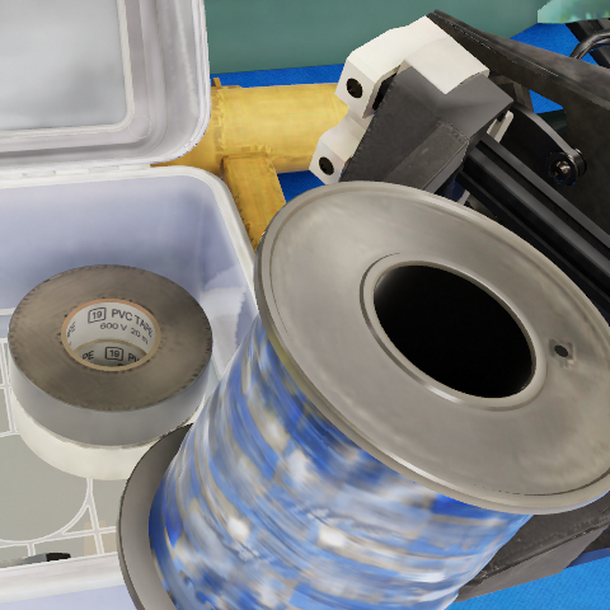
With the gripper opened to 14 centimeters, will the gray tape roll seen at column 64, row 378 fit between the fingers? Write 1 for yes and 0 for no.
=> 1
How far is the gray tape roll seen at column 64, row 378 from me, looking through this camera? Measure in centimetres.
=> 43.4
